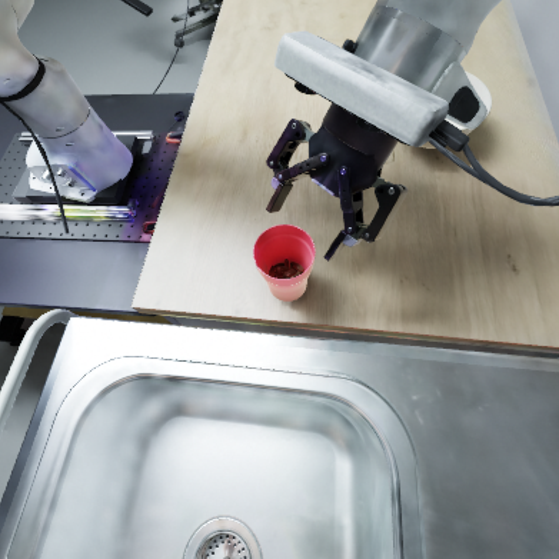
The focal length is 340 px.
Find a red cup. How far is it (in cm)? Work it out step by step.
Pixel: (270, 252)
Edge pixels: (260, 274), (314, 247)
Apparent size = sqrt((314 - 260)**2 + (274 - 247)**2) = 60 px
True size ~ 7.5 cm
Depth = focal length * true size / apparent size = 340 * 7.5 / 60 = 42.5 cm
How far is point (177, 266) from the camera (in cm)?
52.4
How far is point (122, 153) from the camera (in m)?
0.72
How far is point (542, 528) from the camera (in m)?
0.35
